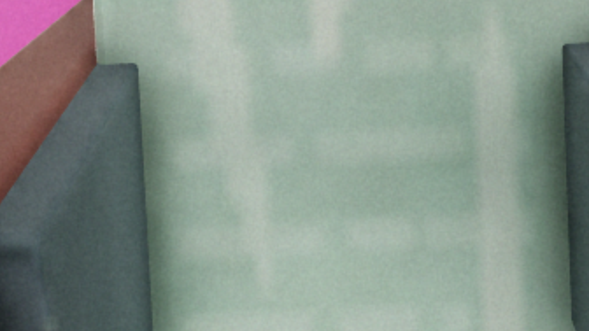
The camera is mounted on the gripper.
Judging from the image, how far is point (430, 233) from point (525, 123), in cm? Spell it out. -> One centimetre
Give me the depth of point (430, 233). Use cm. Spell it out. -> Eight centimetres
what depth is point (398, 193) at
Use cm. Spell it out. -> Eight centimetres
